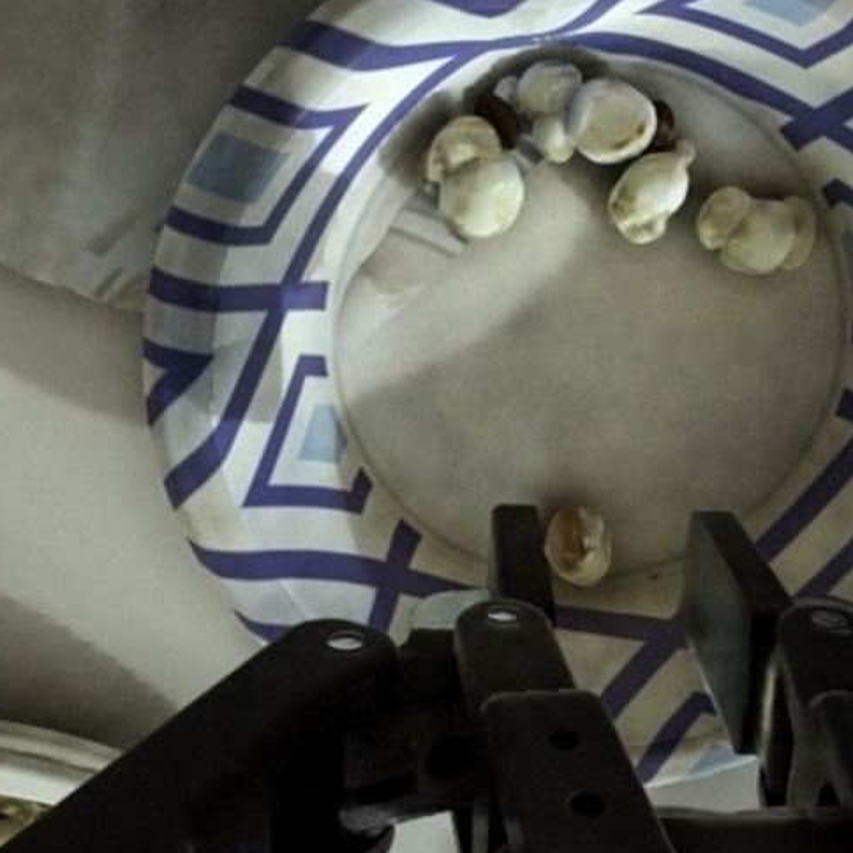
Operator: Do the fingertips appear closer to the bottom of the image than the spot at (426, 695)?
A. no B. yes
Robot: A.
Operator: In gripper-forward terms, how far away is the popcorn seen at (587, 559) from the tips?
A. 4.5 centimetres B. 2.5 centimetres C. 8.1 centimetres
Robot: B.
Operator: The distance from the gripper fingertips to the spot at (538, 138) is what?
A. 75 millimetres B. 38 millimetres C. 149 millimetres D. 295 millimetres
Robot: A.
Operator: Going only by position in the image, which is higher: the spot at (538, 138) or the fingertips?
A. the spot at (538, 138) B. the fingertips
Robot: A.
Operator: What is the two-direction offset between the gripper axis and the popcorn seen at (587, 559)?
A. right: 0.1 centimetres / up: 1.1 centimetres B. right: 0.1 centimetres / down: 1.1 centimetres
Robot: B.
